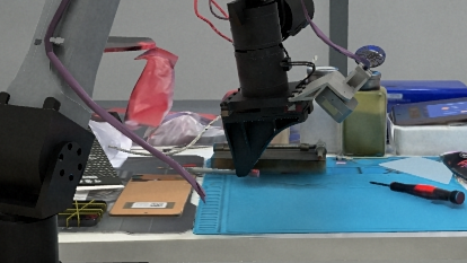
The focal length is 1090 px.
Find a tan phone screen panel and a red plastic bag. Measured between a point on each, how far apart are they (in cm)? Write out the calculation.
Tan phone screen panel: pixel (156, 200), depth ~ 122.1 cm
Red plastic bag: pixel (149, 93), depth ~ 151.1 cm
Gap in the image plane ~ 14.7 cm
Depth gap = 151.1 - 122.1 = 29.0 cm
Straight-line distance = sqrt(gap in the image plane**2 + depth gap**2) = sqrt(14.7**2 + 29.0**2) = 32.5 cm
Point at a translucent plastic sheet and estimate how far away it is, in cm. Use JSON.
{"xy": [430, 166], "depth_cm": 139.3}
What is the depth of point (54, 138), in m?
0.91
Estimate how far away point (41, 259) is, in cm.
91.8
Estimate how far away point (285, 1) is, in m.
1.28
